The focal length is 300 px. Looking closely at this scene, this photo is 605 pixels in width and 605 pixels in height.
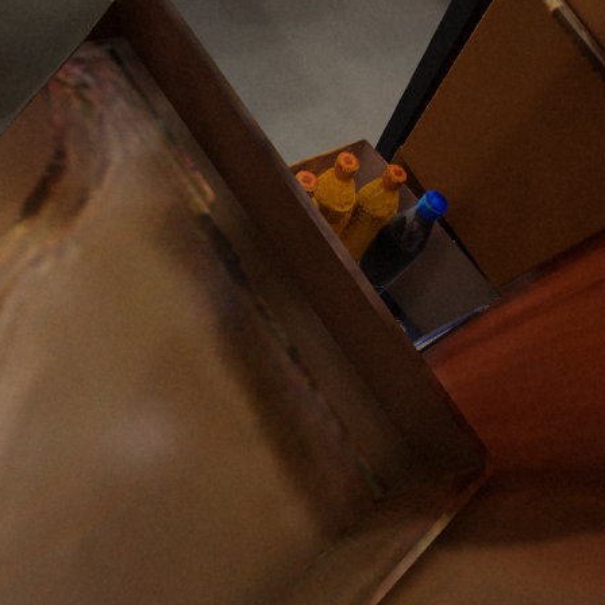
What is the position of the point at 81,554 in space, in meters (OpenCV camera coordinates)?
(-0.072, 0.084, 0.083)

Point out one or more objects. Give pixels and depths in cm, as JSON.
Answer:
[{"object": "brown carton", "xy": [532, 84], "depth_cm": 43.7}]

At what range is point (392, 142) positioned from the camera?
79.3 cm

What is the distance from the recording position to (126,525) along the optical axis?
89 mm

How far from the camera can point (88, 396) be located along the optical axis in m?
0.106

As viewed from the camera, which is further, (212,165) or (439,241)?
(439,241)

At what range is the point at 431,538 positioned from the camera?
7.6 cm

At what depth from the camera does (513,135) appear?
466 mm

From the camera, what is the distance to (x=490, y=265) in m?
0.539

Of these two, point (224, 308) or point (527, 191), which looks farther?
point (527, 191)

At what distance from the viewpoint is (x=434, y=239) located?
0.622 m

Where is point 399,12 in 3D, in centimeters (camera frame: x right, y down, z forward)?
(34.8, -93.7, 133.2)

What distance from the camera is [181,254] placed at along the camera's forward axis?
142 mm

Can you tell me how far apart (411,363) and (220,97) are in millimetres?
122

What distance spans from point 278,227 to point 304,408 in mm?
78

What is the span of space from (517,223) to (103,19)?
20.46 inches

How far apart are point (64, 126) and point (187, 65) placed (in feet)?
0.199
